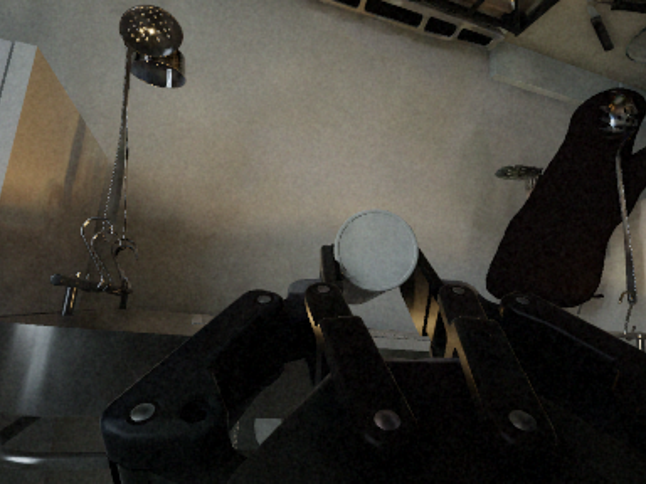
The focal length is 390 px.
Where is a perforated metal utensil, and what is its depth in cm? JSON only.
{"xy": [167, 39], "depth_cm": 52.4}
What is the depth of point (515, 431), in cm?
7.0
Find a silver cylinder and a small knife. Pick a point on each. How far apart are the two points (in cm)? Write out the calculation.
Silver cylinder: pixel (377, 244), depth ~ 15.1 cm
Small knife: pixel (606, 42), depth ~ 96.9 cm
Offset in the image plane ~ 84.0 cm
Depth offset = 96.9 - 15.1 = 81.8 cm
Straight-line distance = sqrt(offset in the image plane**2 + depth offset**2) = sqrt(84.0**2 + 81.8**2) = 117.2 cm
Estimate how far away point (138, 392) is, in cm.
8.0
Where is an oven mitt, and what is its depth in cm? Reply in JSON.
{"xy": [564, 219], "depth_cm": 68.6}
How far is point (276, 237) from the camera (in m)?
0.768
